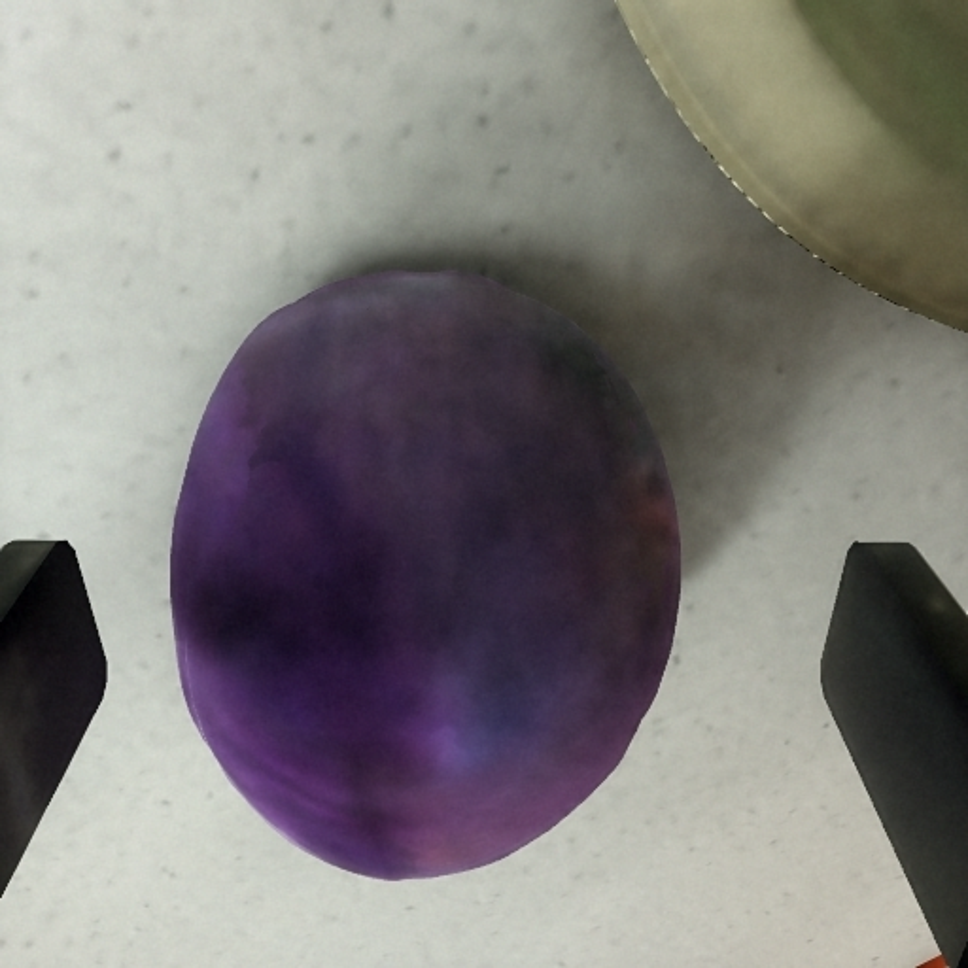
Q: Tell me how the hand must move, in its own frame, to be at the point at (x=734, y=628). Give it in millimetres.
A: 51 mm right, 48 mm down, 42 mm forward
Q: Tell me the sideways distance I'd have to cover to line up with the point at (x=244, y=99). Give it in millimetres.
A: 29 mm left
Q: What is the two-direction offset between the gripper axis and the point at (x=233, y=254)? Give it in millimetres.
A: 34 mm left, 28 mm up
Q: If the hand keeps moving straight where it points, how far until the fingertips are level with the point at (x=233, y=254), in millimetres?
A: 34 mm
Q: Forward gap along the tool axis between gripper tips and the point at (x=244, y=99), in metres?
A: 0.033 m
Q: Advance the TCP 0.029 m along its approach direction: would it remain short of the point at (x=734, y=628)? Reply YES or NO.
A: YES
